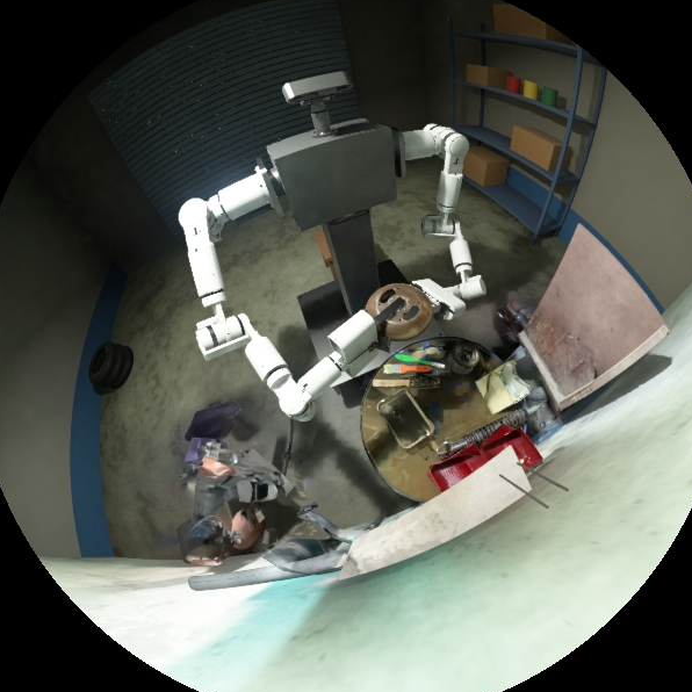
- point (315, 166) or the wooden handled wire brush seen at (425, 382) in front: point (315, 166)
- farther target (the brown drum seen at (399, 328), the shallow rectangular tray seen at (411, 431)): shallow rectangular tray
- point (381, 182) depth value (m): 0.618
